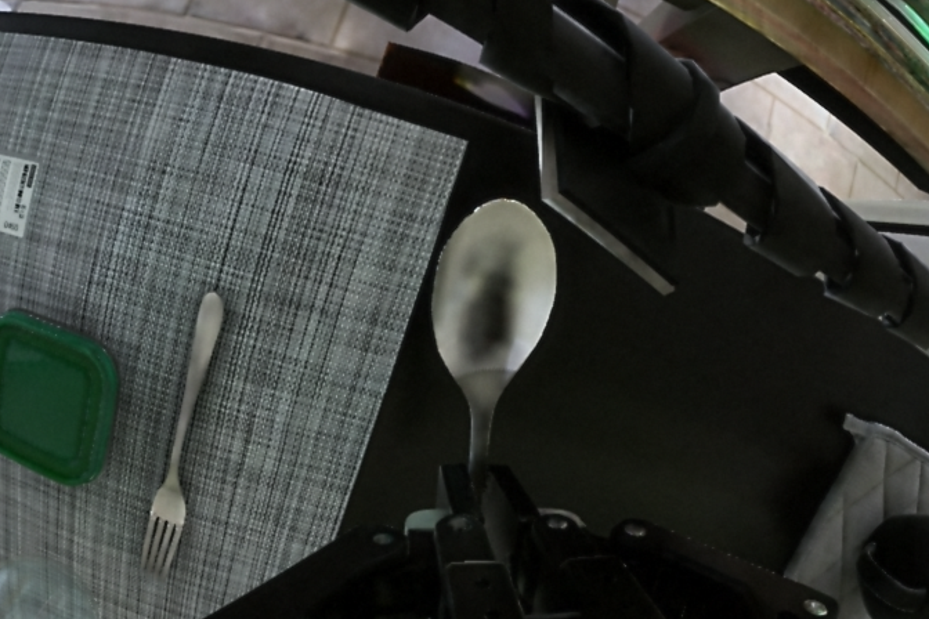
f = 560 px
Which side would I find the fork at (174, 511) on relative to my fingers, left or right?
=> Left
What is the depth gap between the gripper fingertips and the black mug, along the approach direction only? A rough figure will do. Write numbers in words.
=> Six centimetres
What's the horizontal offset of the black mug from the tool tip in this view? A rough figure will do. Write numbers in words.
=> Right by thirty-seven centimetres
Moving forward 30 centimetres along where it's aimed, does the hand stay short of the fork at (174, 511)?
=> No
